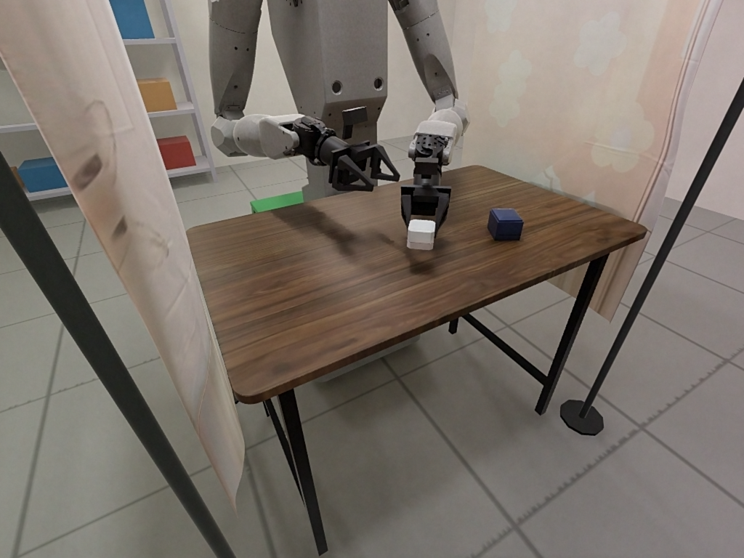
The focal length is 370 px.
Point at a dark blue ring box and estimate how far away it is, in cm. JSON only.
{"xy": [498, 225], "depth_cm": 81.4}
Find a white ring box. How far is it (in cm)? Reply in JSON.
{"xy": [423, 235], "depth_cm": 68.1}
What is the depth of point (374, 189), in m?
1.122
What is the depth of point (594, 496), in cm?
106.7
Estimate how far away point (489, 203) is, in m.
1.019
